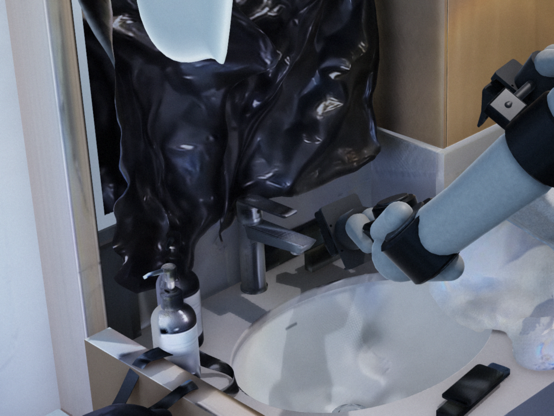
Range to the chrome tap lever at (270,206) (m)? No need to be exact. 2.0 meters.
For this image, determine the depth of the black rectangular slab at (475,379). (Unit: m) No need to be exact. 1.8 meters.
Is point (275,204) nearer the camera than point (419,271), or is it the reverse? Point (419,271).
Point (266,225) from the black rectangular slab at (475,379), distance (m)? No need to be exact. 0.4 meters.
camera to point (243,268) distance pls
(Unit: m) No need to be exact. 2.1 meters.
